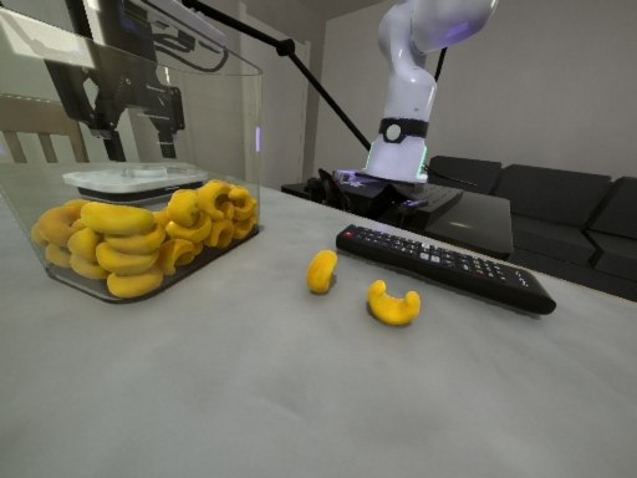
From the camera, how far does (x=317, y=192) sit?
55.3 cm

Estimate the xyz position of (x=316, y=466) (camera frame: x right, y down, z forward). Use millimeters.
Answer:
(-1, 79, 74)

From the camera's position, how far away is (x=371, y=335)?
12.7 cm

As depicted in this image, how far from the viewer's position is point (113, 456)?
0.071m

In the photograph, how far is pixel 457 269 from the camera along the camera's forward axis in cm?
16.6

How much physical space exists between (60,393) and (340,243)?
0.603 ft

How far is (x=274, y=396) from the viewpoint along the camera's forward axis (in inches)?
3.62

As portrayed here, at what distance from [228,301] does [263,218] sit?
165mm

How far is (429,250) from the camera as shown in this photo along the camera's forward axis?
0.193 meters

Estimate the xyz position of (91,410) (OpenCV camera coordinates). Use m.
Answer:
(-0.088, 0.066, 0.081)

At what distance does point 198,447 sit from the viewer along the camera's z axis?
75 millimetres

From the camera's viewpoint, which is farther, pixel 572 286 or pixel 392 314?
pixel 572 286

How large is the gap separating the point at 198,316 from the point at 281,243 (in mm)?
113

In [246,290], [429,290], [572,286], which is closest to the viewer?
[246,290]

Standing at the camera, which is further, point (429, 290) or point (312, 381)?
point (429, 290)

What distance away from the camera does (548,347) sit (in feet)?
0.434

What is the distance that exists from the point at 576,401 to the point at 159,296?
23.8cm

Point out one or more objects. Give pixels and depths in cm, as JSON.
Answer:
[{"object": "puff", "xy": [393, 315], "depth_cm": 13.1}, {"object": "black remote control", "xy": [513, 286], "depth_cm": 15.1}]
